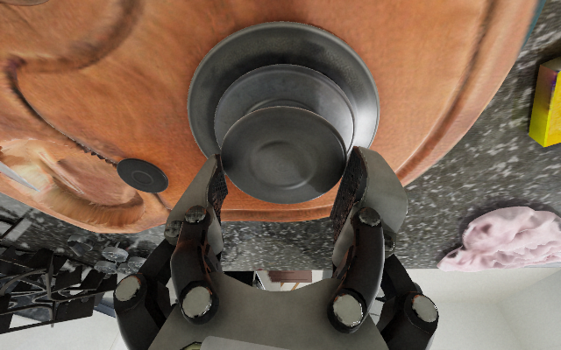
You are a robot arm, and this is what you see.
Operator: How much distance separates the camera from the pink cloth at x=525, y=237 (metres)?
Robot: ~0.300 metres
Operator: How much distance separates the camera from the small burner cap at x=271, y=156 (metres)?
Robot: ~0.126 metres
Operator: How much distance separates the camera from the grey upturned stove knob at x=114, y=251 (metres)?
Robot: ~0.398 metres
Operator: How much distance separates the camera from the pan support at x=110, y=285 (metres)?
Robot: ~0.504 metres
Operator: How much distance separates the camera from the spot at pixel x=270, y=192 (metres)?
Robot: ~0.148 metres
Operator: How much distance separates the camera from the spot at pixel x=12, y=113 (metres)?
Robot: ~0.162 metres
